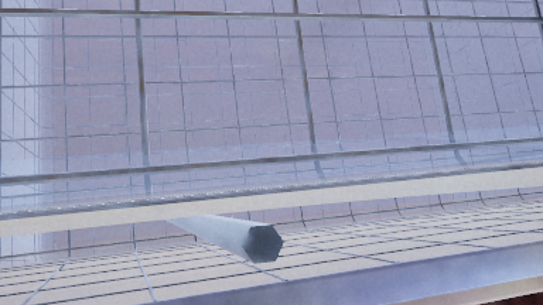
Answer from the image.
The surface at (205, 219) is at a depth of 1.1 inches.
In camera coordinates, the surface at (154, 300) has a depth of 5.3 inches.
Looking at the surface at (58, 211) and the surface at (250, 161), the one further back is the surface at (250, 161).
